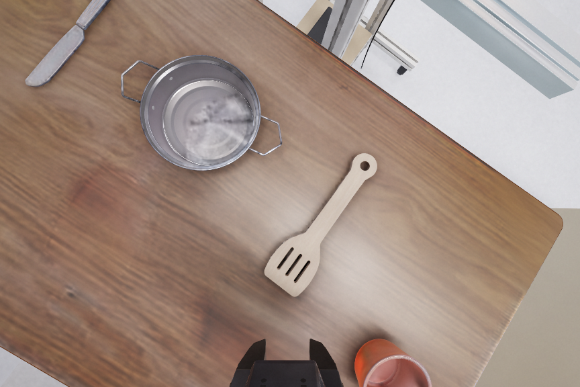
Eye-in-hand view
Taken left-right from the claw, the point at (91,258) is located 17.9 centimeters to the left.
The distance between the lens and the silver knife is 23.3 centimeters.
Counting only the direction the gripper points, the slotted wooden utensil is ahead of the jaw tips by 6.8 centimeters.
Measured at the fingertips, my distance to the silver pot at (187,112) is 22.3 centimeters.
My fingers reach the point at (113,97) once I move 16.5 centimeters to the left, 20.2 centimeters up and 6.1 centimeters forward.
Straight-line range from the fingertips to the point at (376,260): 12.7 centimeters.
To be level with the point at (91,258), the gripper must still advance 5.7 centimeters.
